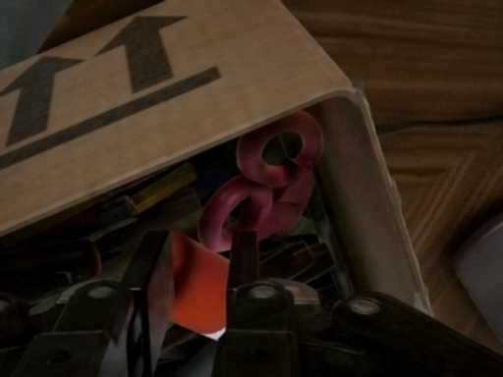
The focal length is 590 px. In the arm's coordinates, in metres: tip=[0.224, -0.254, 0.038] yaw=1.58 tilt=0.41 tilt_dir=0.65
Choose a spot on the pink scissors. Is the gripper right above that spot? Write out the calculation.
Pink scissors: pixel (283, 194)
Going straight down, the gripper lands at: (178, 181)
Error right in the picture ≈ 0.031 m
Error up in the picture ≈ 0.001 m
Picture right, in the arm's axes = (cos(yaw), sin(yaw)) = (cos(1.58), sin(1.58)) = (-0.009, 1.000)
Picture up, in the arm's axes = (-sin(yaw), cos(yaw)) = (-1.000, -0.009)
Move = error right × picture right + error up × picture up = 0.031 × (-0.009, 1.000) + 0.001 × (-1.000, -0.009) = (-0.001, 0.031) m
Target = tip + move = (0.224, -0.254) + (-0.001, 0.031) = (0.223, -0.223) m
Length of the move = √((-0.001)² + 0.031²) = 0.031 m
Lined up (within 0.02 m)? 0.031 ≥ 0.02, so no
